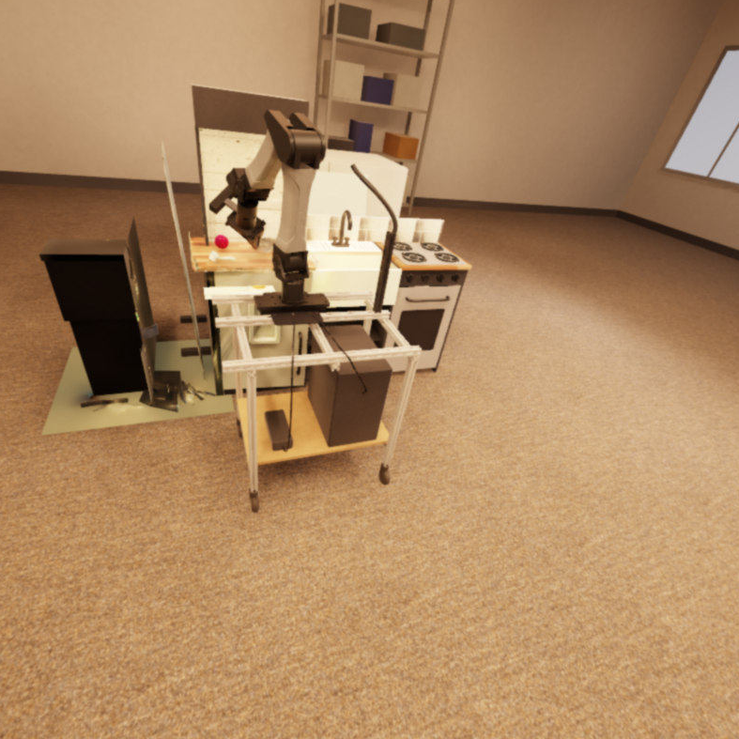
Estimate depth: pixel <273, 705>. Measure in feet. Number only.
2.5
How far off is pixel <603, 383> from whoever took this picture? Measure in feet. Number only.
6.7
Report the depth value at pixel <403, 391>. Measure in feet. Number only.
3.6
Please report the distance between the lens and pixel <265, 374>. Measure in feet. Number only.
5.0
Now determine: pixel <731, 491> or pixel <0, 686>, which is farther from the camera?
pixel <731, 491>
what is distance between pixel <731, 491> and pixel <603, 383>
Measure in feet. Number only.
2.2
